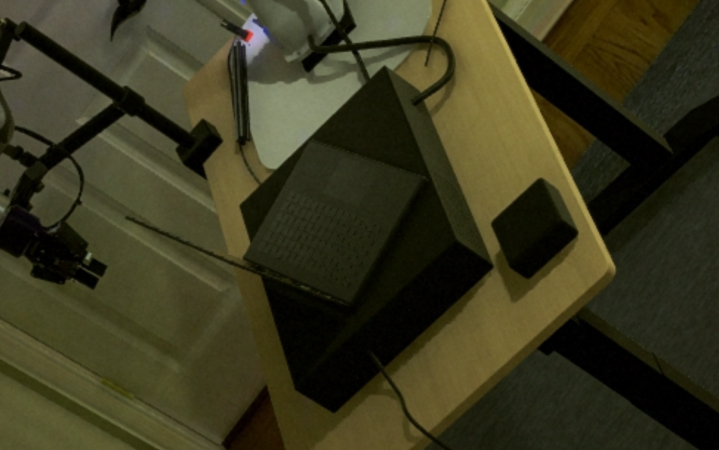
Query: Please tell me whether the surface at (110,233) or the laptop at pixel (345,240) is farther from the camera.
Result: surface at (110,233)
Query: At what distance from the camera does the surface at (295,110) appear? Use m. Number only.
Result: 4.37
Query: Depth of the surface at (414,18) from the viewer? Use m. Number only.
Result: 4.24
